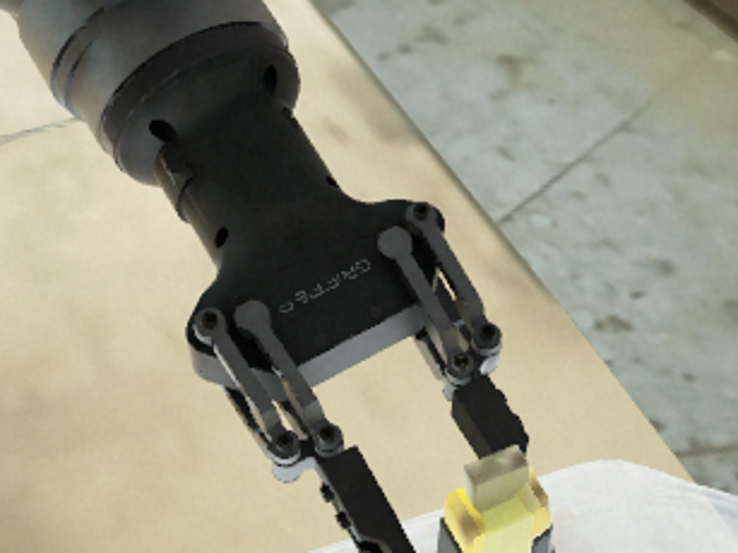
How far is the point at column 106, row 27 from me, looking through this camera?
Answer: 61.8 centimeters
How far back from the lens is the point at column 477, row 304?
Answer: 59.0 centimeters
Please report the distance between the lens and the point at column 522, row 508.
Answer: 52.7 centimeters
